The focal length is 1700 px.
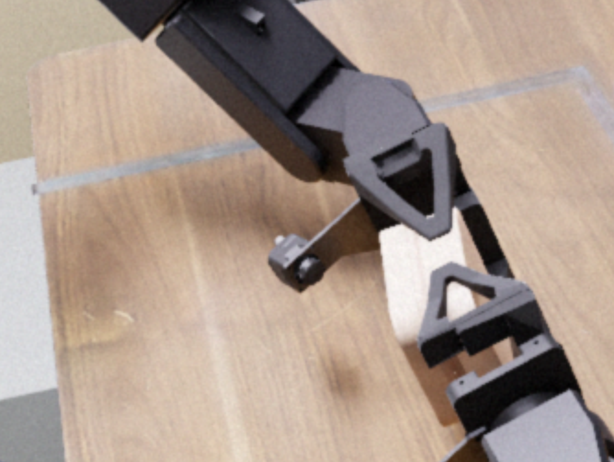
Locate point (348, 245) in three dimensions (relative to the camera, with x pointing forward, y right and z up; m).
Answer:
(1.112, 0.027, -0.010)

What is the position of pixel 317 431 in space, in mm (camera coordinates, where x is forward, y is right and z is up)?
(1127, 7, -133)

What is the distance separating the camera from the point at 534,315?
2.943 ft

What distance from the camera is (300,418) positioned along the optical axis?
114.0cm

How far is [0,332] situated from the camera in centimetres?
217.9

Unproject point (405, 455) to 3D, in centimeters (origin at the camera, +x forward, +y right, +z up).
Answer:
(109.7, 6.3, -14.5)

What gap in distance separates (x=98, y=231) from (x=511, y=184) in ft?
1.070

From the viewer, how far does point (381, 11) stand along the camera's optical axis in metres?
1.561

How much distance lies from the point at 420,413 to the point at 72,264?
332 millimetres

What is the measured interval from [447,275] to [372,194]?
0.090 m

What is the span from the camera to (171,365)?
3.949 ft

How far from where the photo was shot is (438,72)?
146.3 cm

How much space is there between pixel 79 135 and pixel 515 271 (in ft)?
1.415

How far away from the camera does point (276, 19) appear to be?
1.180m

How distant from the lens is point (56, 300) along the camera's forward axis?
4.210 ft

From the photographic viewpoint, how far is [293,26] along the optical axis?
3.882 feet
